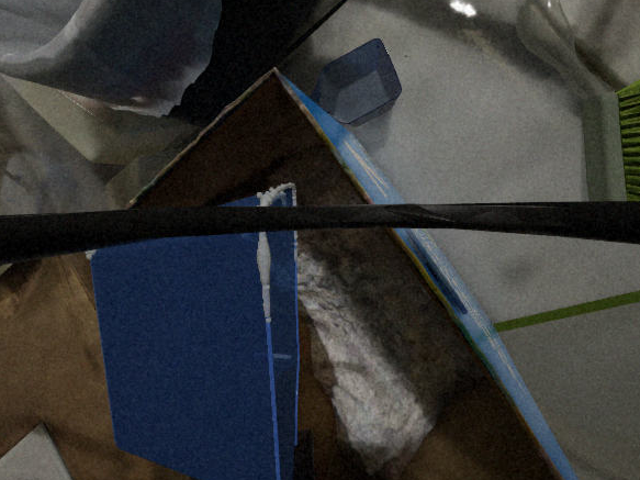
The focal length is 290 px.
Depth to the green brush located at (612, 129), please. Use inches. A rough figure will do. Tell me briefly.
Depth: 11 in.
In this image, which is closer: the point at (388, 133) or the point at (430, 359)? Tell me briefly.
The point at (430, 359) is nearer.
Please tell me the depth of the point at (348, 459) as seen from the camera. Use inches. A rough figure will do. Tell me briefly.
Looks like 10 in.
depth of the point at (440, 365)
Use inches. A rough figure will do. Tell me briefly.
Roughly 11 in.
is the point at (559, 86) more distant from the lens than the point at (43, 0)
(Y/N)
Y
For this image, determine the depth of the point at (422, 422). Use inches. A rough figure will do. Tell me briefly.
It's 11 in away.
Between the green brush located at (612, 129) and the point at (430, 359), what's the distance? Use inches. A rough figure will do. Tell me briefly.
Close to 11 in.
